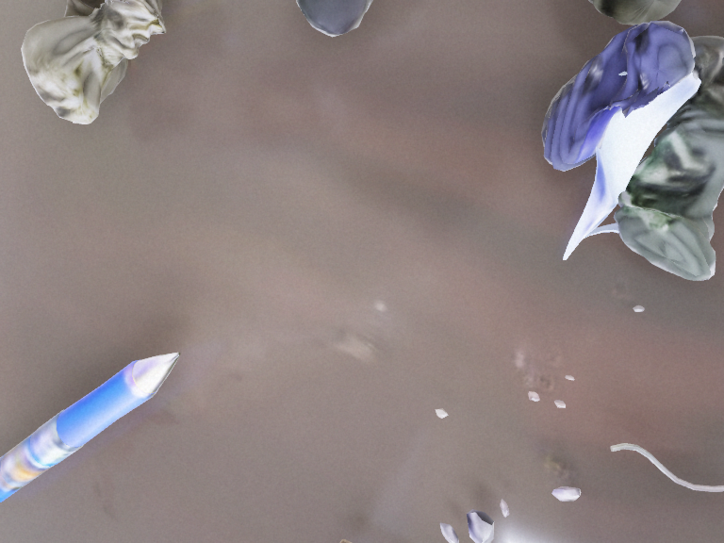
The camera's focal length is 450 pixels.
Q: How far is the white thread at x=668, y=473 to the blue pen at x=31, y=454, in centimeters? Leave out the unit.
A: 19.8
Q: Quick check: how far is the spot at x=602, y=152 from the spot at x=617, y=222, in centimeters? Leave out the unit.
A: 1.6
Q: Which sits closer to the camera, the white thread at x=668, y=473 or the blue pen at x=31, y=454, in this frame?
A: white thread
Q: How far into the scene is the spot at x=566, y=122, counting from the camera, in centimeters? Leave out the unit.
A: 9.5
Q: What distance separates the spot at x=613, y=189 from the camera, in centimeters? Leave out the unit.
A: 9.3
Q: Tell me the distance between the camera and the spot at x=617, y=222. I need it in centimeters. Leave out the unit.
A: 9.8
